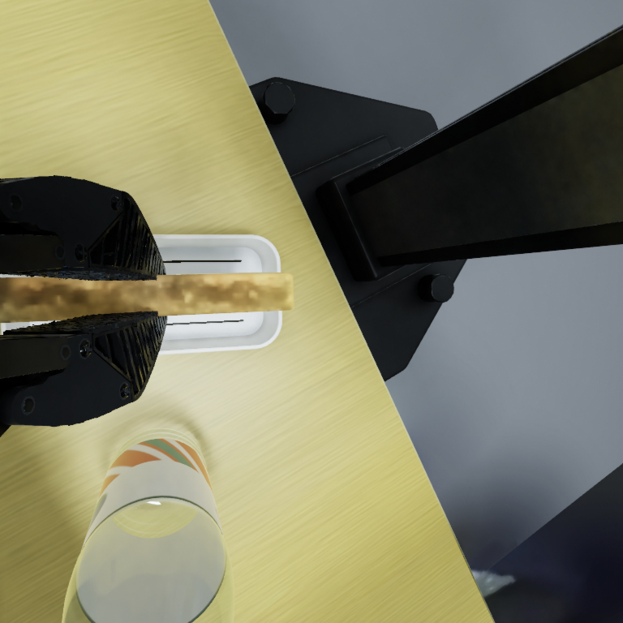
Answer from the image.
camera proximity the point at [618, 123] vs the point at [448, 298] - the point at [618, 123]
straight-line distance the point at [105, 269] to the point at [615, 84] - 33.9 cm
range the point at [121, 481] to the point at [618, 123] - 38.1 cm
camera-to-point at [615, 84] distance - 30.7 cm
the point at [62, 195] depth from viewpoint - 11.8 cm
